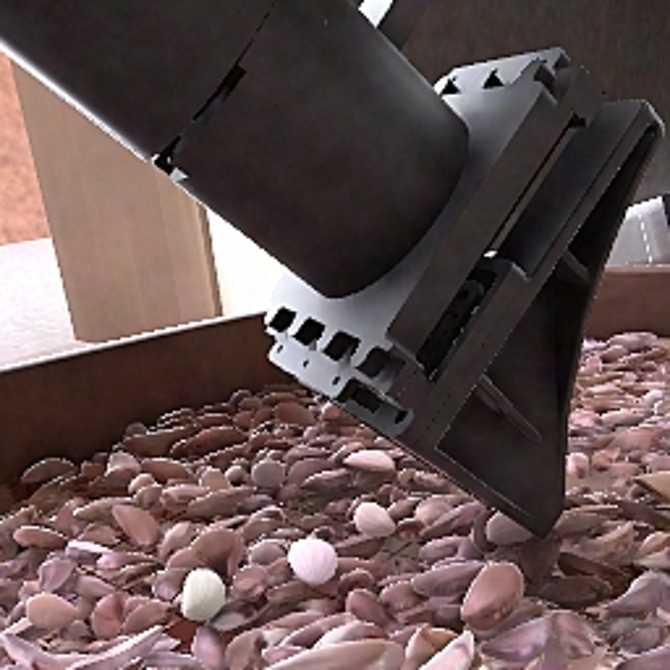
quick q: the surface at x=430, y=372 under 36 centimetres from the cam? Yes or no?
Answer:
Yes.
Estimate the camera's range to the surface at x=231, y=472. Measure in centimeters. A rough figure will do. Don't use digits.
Answer:
Thirty-four centimetres.
Along the viewing direction, how far away is the surface at x=242, y=477, in centimeters? A rough figure will do. Don't use digits.
Answer:
Thirty-three centimetres.
between the surface at x=412, y=592 and the surface at x=210, y=129 which is further from camera
Answer:
The surface at x=412, y=592.
Depth reading at the surface at x=218, y=566, in centimeters? A rough figure will do. Don't use digits.
Answer:
Twenty-four centimetres.
Please verify whether the lens is less than 10 centimetres from the surface at x=289, y=6. Yes or no?
Answer:
No.
How far are the surface at x=218, y=566 and the surface at x=430, y=372 from each other, in centimeters? A rough figure will do. Don't use digits.
Answer:
Ten centimetres.
How far off is the surface at x=412, y=592 from the surface at x=231, y=472, in centimeters? A rough figure will do. Don't use digits.
Answer:
Fourteen centimetres.
